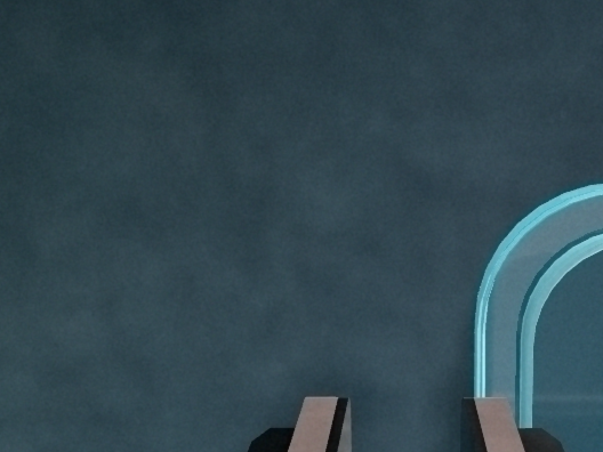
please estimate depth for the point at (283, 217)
The camera is 0.183 meters from the point at (283, 217).

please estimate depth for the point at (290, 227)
The camera is 0.183 meters from the point at (290, 227).

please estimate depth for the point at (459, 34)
The camera is 0.174 meters from the point at (459, 34).

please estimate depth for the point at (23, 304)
The camera is 0.191 meters from the point at (23, 304).

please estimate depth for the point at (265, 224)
The camera is 0.184 meters from the point at (265, 224).

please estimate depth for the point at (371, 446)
The camera is 0.189 meters from the point at (371, 446).

